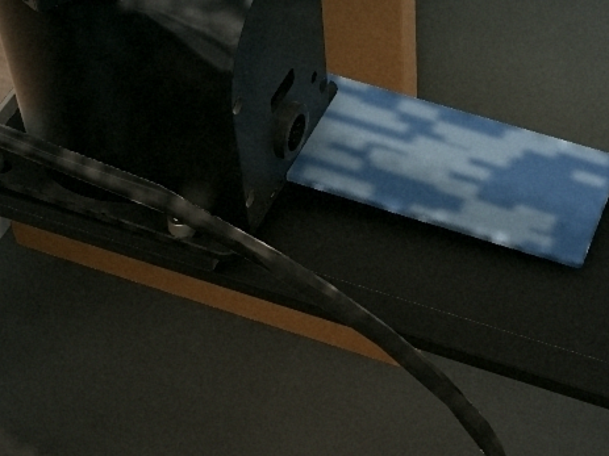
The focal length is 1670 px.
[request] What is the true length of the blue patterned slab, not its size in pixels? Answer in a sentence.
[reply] My estimate is 9.5 centimetres.
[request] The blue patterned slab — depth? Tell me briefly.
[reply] 51.9 centimetres.
